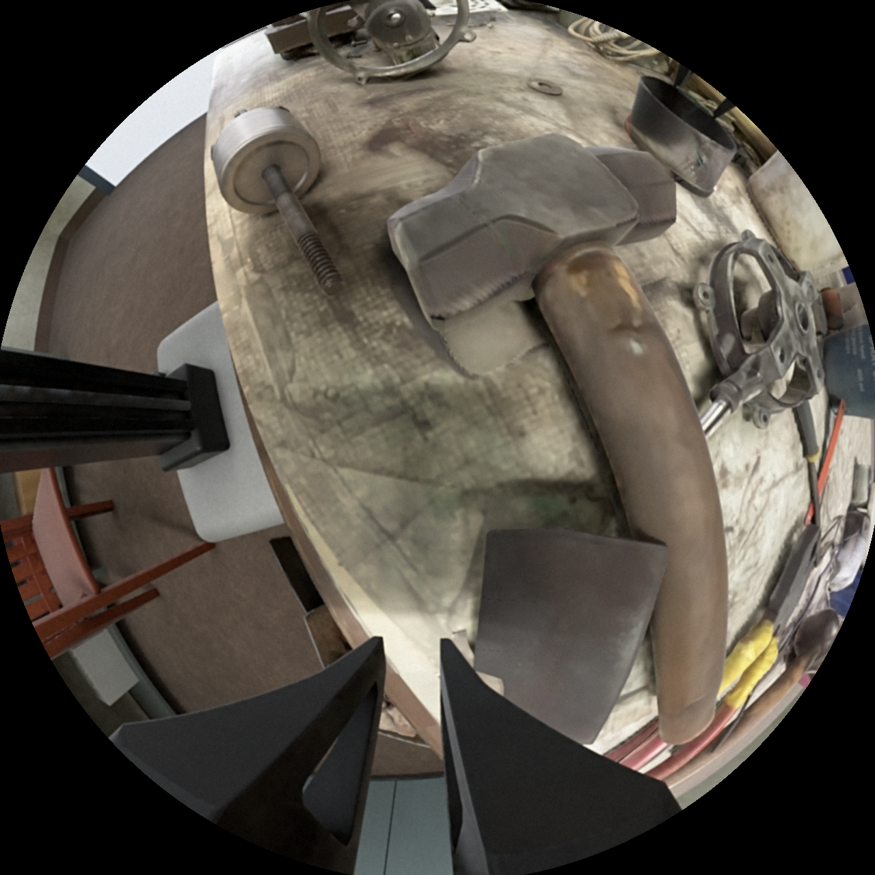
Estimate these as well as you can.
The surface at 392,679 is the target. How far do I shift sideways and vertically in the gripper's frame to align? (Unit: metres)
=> Left by 0.012 m; down by 0.040 m.
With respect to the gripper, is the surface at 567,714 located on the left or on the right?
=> Right.
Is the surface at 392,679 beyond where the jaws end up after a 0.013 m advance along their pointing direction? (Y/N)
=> Y.
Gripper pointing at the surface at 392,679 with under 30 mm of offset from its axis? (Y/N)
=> N.
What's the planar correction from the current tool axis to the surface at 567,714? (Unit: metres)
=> Right by 0.062 m; down by 0.052 m.
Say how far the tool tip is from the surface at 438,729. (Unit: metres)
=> 0.084 m.
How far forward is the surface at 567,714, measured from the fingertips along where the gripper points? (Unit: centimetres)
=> 0.5 cm.
